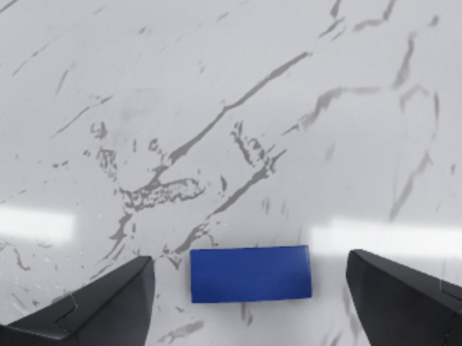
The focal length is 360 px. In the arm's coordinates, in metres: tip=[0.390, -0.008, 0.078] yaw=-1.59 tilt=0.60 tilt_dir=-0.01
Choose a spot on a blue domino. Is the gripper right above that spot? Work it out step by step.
Blue domino: at (208, 270)
Where the gripper would land: (248, 275)
Gap right in the picture ~ -0.014 m
Gap up in the picture ~ 0.002 m
Picture right, in the arm's axes = (cos(yaw), sin(yaw)) = (cos(-1.59), sin(-1.59)) = (-0.019, -1.000)
Picture up, in the arm's axes = (-sin(yaw), cos(yaw)) = (1.000, -0.019)
Move = gap right * picture right + gap up * picture up = -0.014 * (-0.019, -1.000) + 0.002 * (1.000, -0.019) = (0.002, 0.014) m
New position = tip + move = (0.390, -0.008) + (0.002, 0.014) = (0.392, 0.006) m
Distance to move = sqrt(0.002**2 + 0.014**2) = 0.014 m
Lined up (within 0.02 m)? 0.014 < 0.02, so yes
